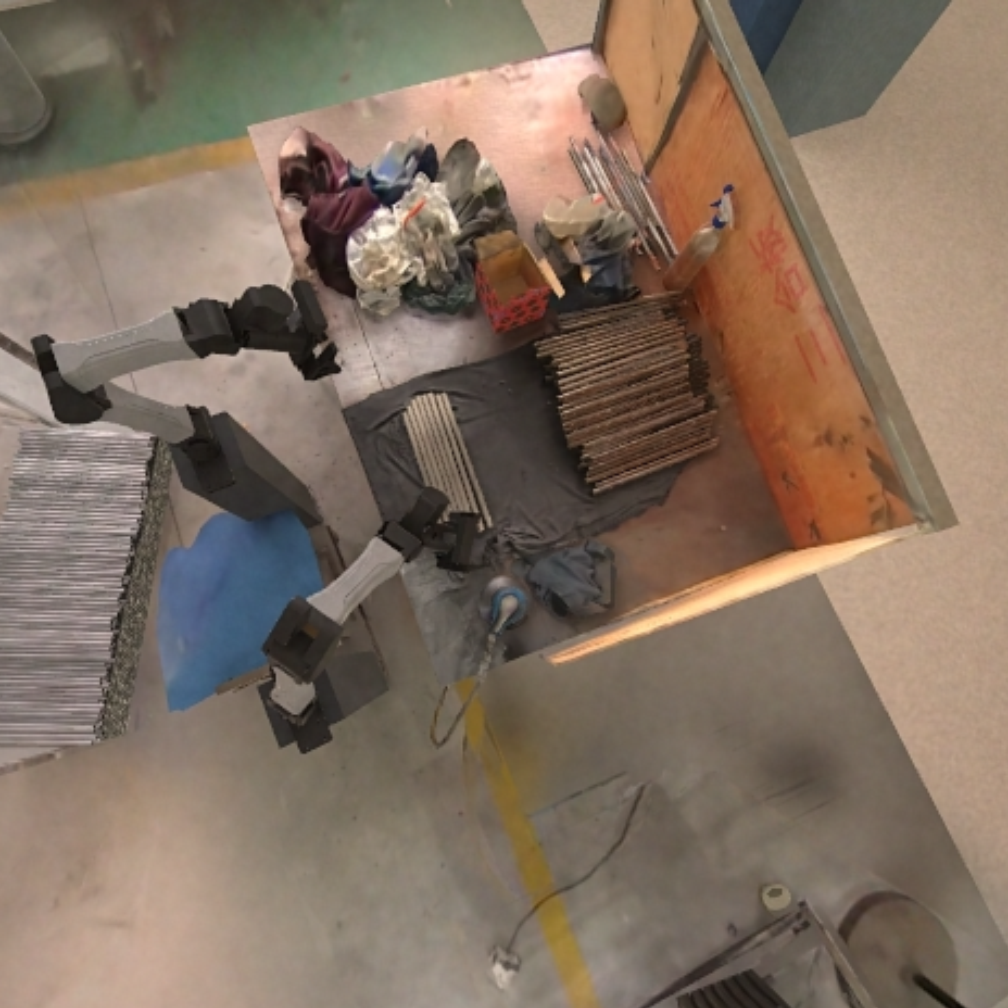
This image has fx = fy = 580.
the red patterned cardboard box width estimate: 0.19m
